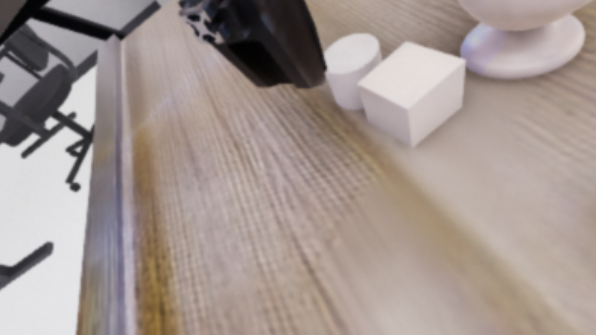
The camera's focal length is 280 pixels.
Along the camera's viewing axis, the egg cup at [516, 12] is 0.121 m out.
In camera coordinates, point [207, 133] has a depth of 0.210 m.
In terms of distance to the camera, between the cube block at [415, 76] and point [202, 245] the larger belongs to point [202, 245].
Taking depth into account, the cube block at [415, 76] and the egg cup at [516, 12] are 0.036 m apart.
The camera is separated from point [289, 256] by 0.143 m.
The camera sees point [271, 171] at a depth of 0.172 m.
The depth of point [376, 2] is 0.215 m.
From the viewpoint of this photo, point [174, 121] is 0.235 m away.
